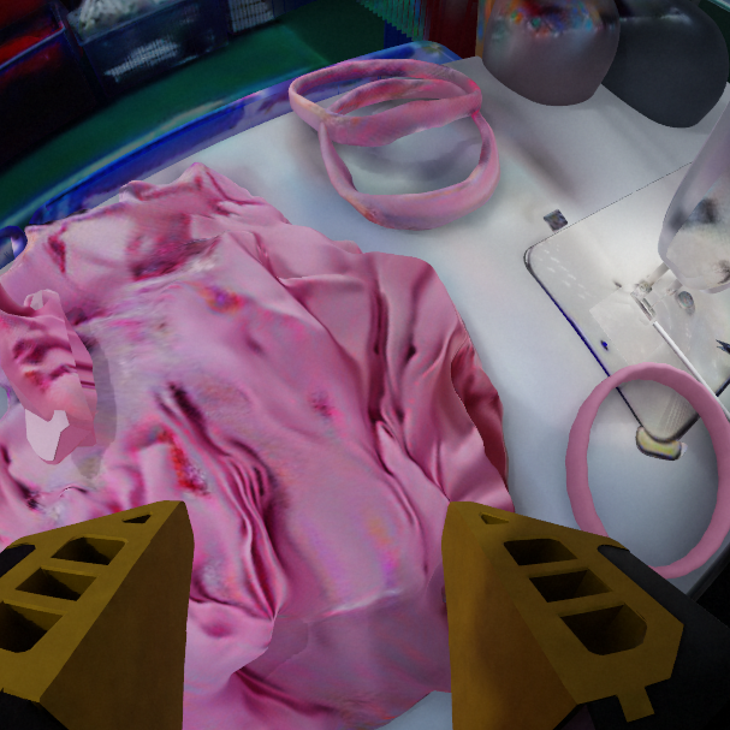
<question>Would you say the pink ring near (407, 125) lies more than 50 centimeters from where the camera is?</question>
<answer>nope</answer>
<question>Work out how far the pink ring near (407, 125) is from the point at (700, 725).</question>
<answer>It's about 36.7 centimeters.</answer>
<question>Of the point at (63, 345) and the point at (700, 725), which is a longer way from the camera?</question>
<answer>Probably the point at (63, 345).</answer>
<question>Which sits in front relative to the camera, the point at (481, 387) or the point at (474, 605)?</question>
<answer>The point at (474, 605), I think.</answer>
